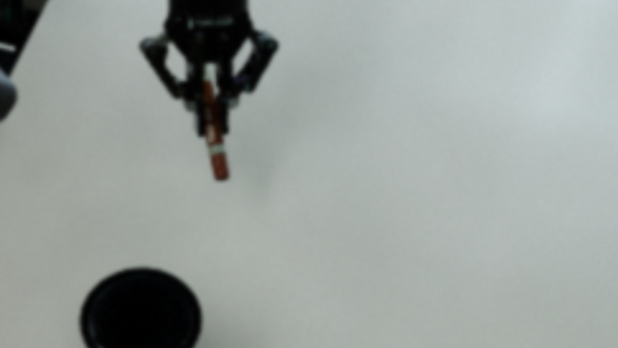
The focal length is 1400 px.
The z-distance from the camera to the marker at pixel <212, 123> is 138 cm.
Along the camera's viewing axis, the point at <64, 166> is 143 cm out.
The dark teal cup at pixel <153, 316> lies at roughly 132 cm from the camera.
